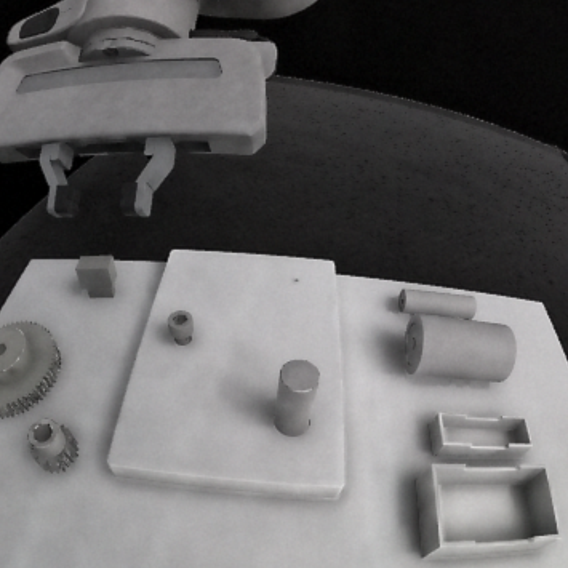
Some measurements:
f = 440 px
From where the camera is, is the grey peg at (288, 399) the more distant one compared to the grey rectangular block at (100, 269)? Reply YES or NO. NO
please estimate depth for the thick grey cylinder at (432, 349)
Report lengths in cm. 21.2 centimeters
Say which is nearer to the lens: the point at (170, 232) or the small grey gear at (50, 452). the small grey gear at (50, 452)
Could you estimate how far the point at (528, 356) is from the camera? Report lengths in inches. 10.0 inches
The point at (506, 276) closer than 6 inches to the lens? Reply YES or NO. NO
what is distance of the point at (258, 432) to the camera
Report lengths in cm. 18.5 centimeters
